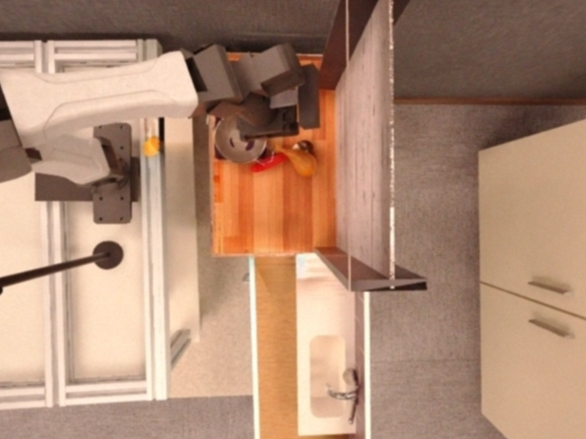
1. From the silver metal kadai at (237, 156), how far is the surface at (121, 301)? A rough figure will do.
The Euclidean distance from the silver metal kadai at (237, 156) to the surface at (121, 301) measures 40 cm.
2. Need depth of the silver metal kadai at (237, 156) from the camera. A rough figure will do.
The camera sees the silver metal kadai at (237, 156) at a depth of 83 cm.
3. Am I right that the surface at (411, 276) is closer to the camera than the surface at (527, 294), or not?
yes
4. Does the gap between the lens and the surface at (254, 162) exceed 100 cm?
no
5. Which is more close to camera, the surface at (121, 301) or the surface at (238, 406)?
Between the surface at (121, 301) and the surface at (238, 406), the one that comes first in depth is the surface at (121, 301).
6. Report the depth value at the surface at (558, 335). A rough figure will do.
The estimated depth of the surface at (558, 335) from the camera is 101 cm.
